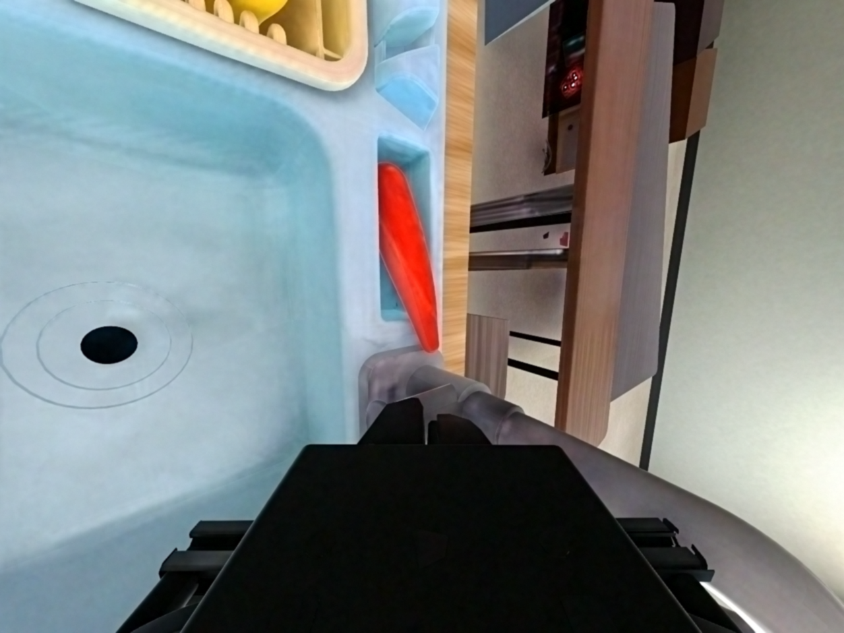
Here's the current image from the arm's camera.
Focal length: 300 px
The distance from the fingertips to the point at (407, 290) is 8.0 cm.
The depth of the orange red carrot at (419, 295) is 15.7 cm.
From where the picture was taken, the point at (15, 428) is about 12.1 cm away.
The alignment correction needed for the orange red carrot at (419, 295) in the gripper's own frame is 0.3 cm to the left and 4.2 cm up.
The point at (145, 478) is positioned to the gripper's left.
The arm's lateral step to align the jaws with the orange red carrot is 0.3 cm to the left.
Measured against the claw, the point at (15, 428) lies left.
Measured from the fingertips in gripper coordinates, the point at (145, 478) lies 14.2 cm to the left, 4.9 cm down and 4.2 cm forward.
